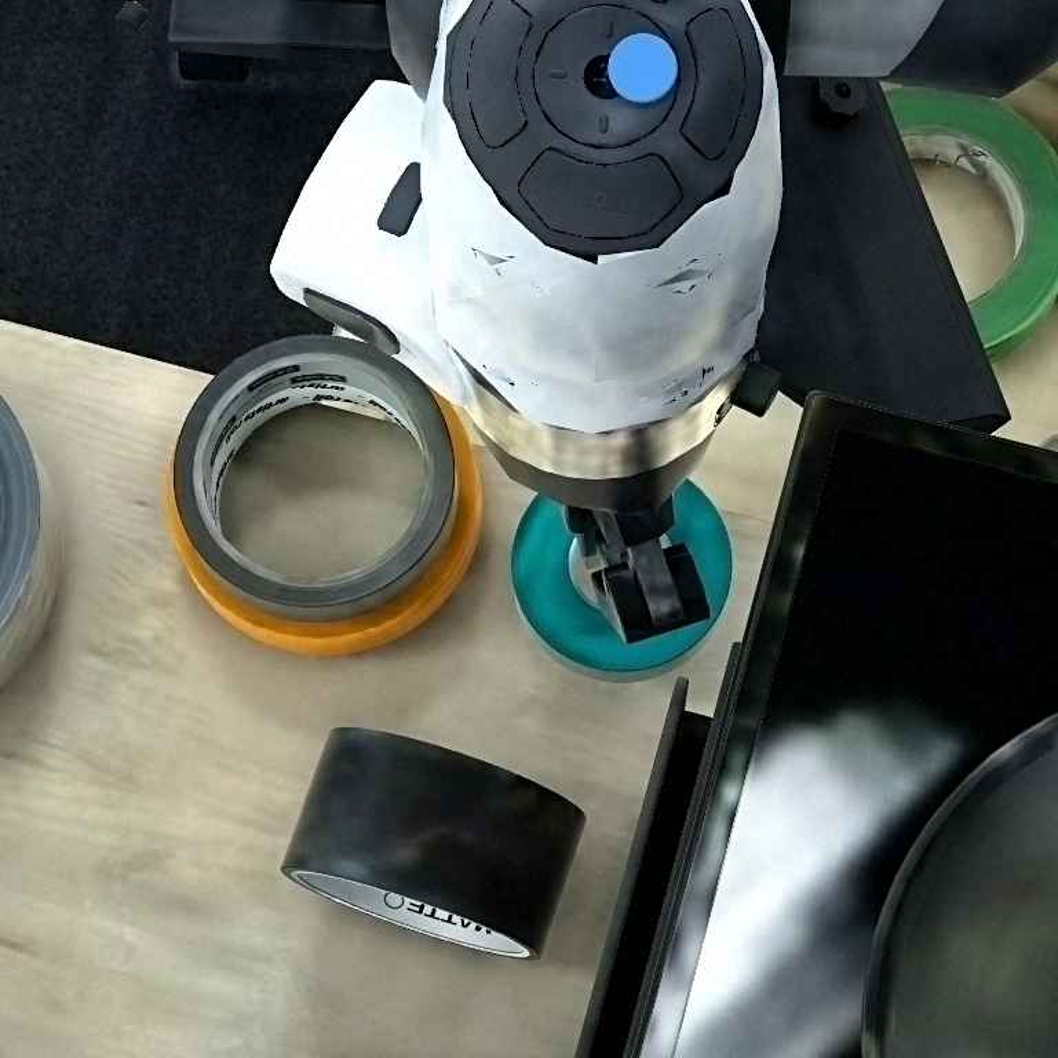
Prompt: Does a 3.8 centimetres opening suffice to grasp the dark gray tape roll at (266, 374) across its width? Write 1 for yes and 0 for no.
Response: 0

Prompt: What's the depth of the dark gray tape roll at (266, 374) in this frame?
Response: approximately 101.2 centimetres

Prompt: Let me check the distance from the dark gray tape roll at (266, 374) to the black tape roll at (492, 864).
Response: approximately 19.2 centimetres

